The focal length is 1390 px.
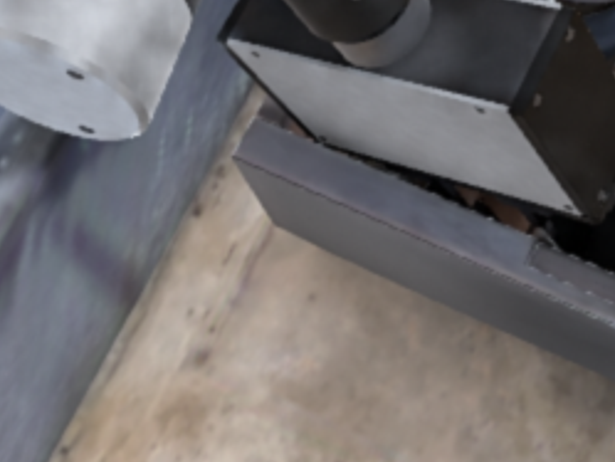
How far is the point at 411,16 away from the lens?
478 mm

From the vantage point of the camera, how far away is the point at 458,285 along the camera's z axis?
0.603 m

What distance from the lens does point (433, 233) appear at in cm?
56.0

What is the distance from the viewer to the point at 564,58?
0.461 m

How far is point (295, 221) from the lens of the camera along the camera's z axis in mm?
640

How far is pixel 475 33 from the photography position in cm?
47.6

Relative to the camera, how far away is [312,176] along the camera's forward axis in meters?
0.575

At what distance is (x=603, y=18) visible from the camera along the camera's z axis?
661mm

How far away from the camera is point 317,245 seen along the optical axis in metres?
0.668
